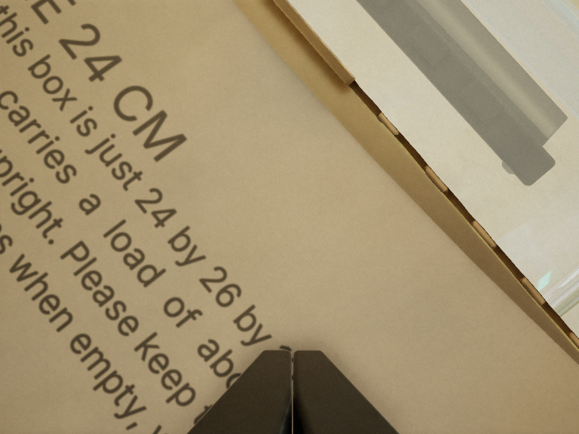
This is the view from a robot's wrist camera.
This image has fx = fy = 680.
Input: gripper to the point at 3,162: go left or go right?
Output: left
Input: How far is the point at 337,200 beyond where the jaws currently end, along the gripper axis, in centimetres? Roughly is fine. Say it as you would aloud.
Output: three centimetres
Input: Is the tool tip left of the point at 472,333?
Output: yes
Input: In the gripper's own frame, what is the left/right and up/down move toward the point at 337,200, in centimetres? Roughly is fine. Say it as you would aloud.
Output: one centimetre right, two centimetres up
